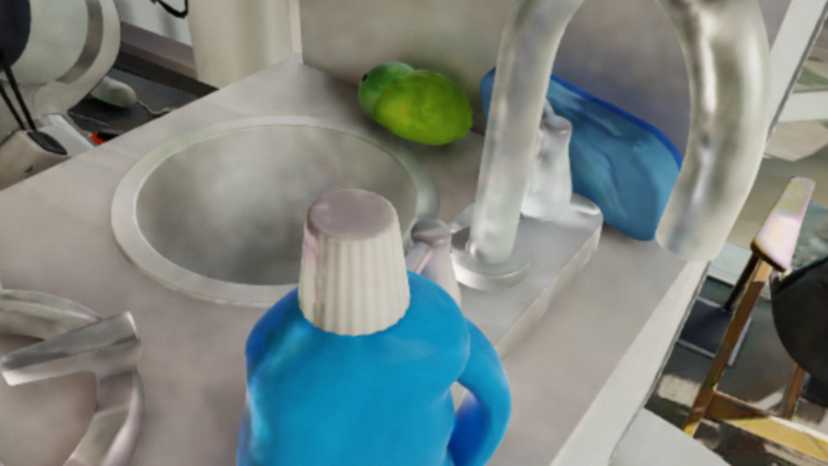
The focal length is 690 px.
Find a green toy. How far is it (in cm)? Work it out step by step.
Location: (437, 108)
Edges: (359, 88), (472, 120)
Size in pixels = √((472 − 359)² + (120 − 88)²) = 117 px
True size ≈ 7.0 cm
Depth = focal length × true size ÷ size in pixels = 690 × 7.0 ÷ 117 = 41.3 cm
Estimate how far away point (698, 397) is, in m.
1.62
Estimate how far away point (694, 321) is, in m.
2.06
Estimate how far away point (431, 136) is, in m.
0.39
